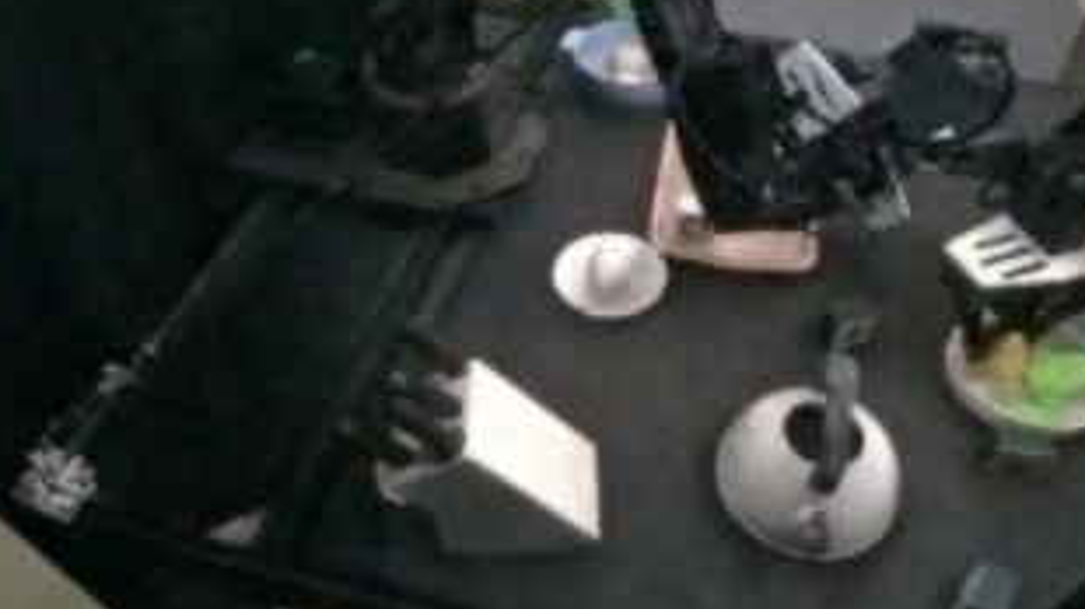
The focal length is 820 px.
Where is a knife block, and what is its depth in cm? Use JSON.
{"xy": [533, 460], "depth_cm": 51.0}
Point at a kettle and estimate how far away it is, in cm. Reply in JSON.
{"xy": [834, 449], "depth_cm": 48.1}
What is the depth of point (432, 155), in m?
0.735
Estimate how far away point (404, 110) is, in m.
0.712
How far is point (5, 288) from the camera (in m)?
0.529
